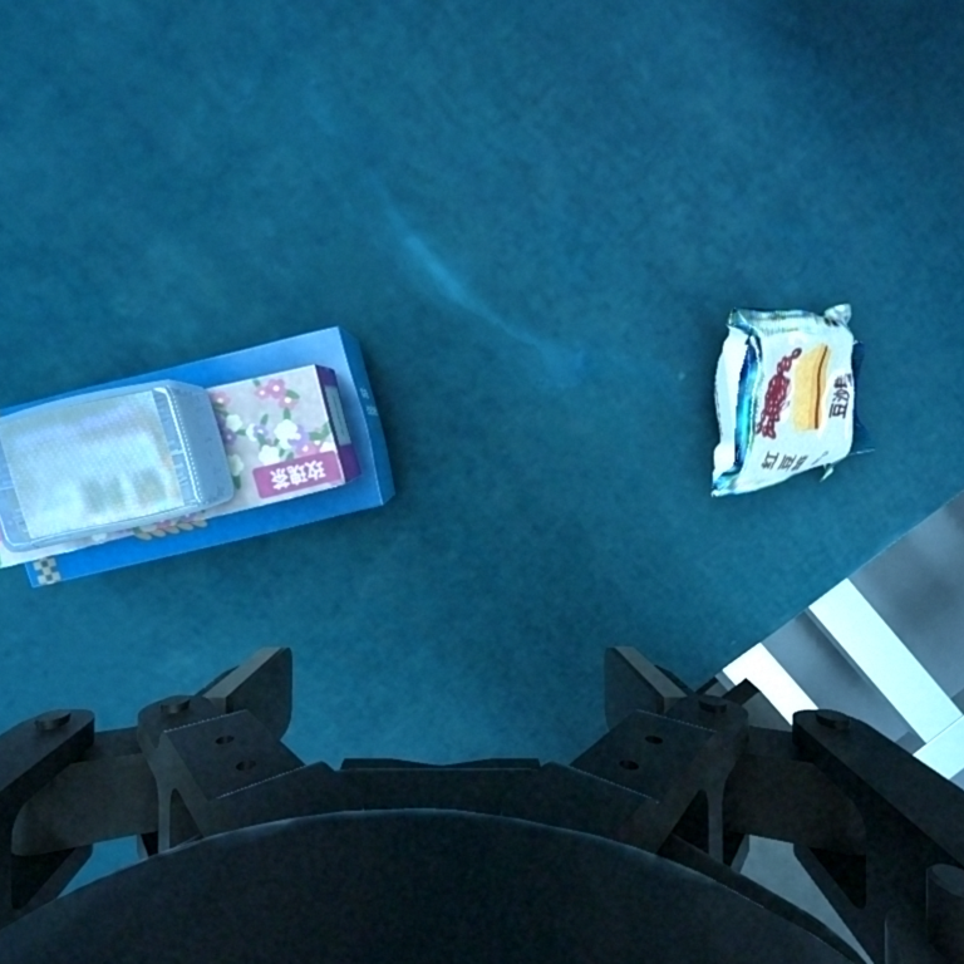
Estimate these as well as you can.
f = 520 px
Input: The translucent plastic container at (124,451) relative to the end effector axis, up/down, as seen from the wrist camera (mm)? Positive means down.
Output: -68
Input: How much more must the gripper move forward for its fingers to be level with the white snack packet at (801,373) (mm)?
Output: 138
Input: how do i move the hand so it points straight at the white snack packet at (801,373), left/right and up/down
I need it in mm. Positive means right and down.
Output: (192, -117)
Input: Advance the TCP 90 millimetres along its approach direction: would it remain short of pixel (401,644)?
Output: Yes.
Input: Relative to where the hand is now, is the translucent plastic container at (124,451) left or right?
Output: left
Input: In this picture, pixel (532,539) is left of the gripper or right?
Output: right
Input: What forward advance puts the fingertips level with the translucent plastic container at (124,451) (mm)?
Output: 61
Input: With depth held fixed, what translation aligns the gripper with pixel (862,472) (mm)? Count right and down as positive.
Output: (260, -63)
